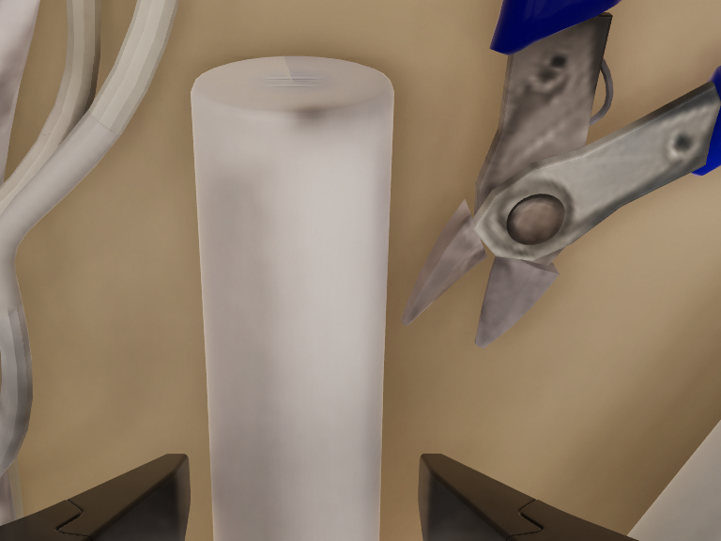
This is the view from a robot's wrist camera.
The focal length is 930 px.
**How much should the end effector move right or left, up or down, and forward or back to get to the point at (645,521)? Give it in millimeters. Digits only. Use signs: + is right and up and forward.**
+66, -15, +6

